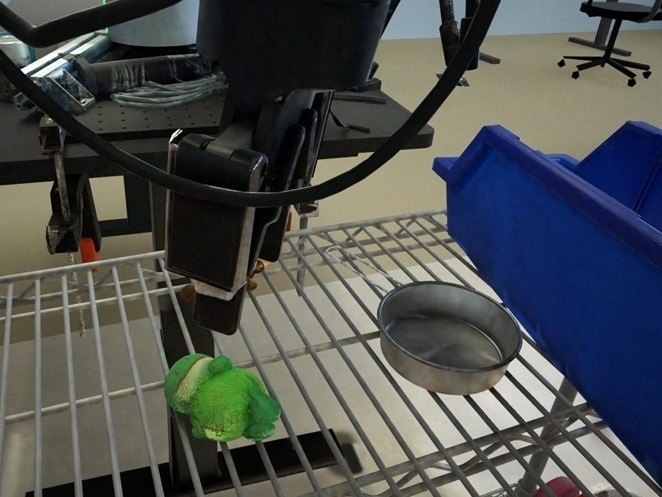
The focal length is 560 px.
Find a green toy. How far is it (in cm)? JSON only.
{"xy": [222, 418], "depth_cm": 31.6}
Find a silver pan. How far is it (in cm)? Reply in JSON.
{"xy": [420, 315], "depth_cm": 43.6}
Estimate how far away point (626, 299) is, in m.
0.314
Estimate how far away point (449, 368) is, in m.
0.346
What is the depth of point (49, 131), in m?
0.536
